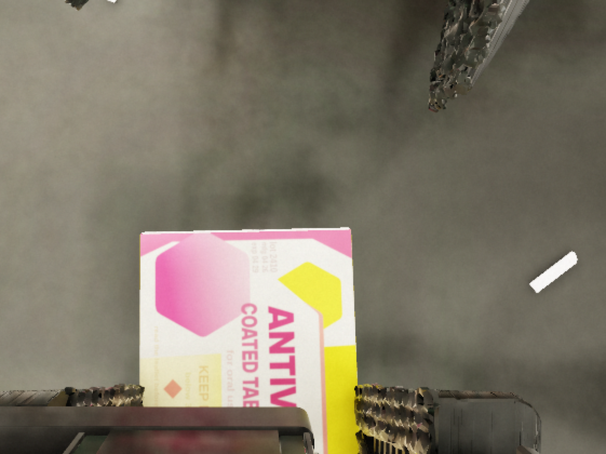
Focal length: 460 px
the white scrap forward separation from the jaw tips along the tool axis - 10 cm
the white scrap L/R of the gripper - right
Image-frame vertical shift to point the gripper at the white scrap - up
